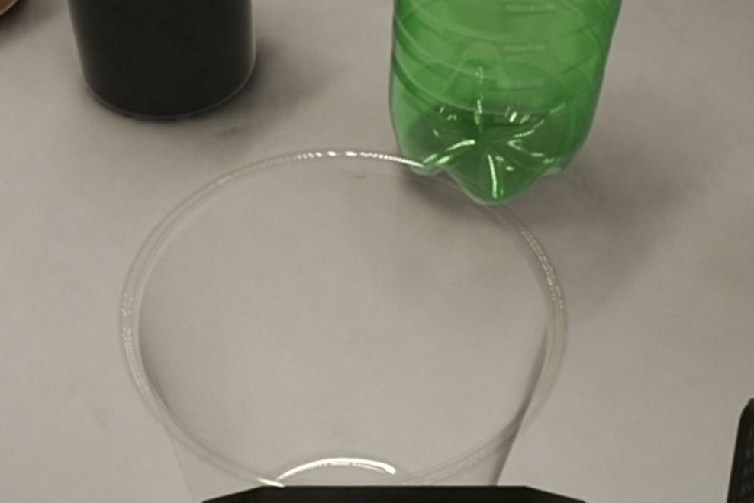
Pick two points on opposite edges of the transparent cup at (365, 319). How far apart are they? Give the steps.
Actual size ≈ 7.2 cm
Edges: (118, 338), (566, 305)
Size in the image = √((566 - 118)² + (338 - 305)²) = 449 px
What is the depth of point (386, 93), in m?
0.358
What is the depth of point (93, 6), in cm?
32.0
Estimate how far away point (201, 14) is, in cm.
32.3
